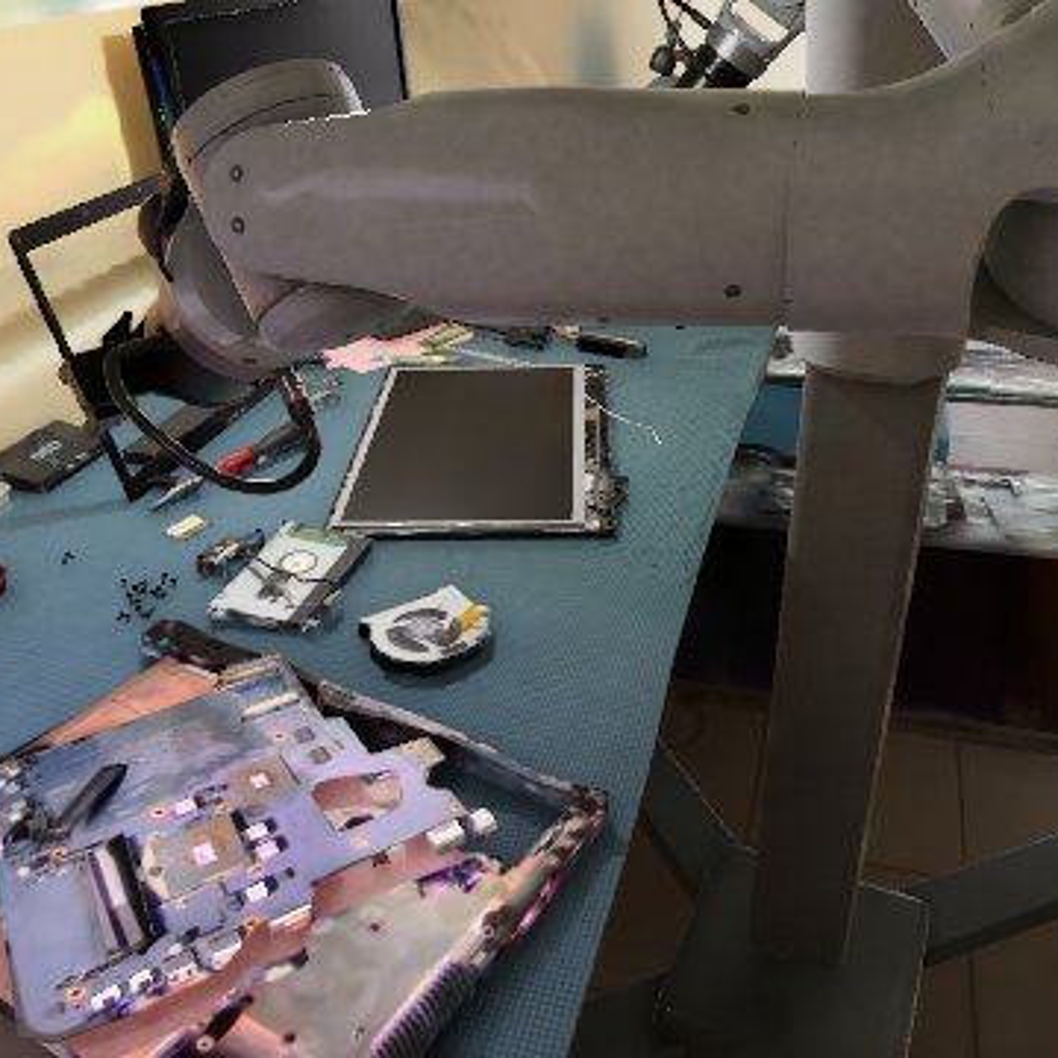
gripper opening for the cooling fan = 8.3 centimeters
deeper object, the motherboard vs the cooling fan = the cooling fan
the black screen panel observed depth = 93.0 centimeters
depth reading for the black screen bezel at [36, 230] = 81.3 centimeters
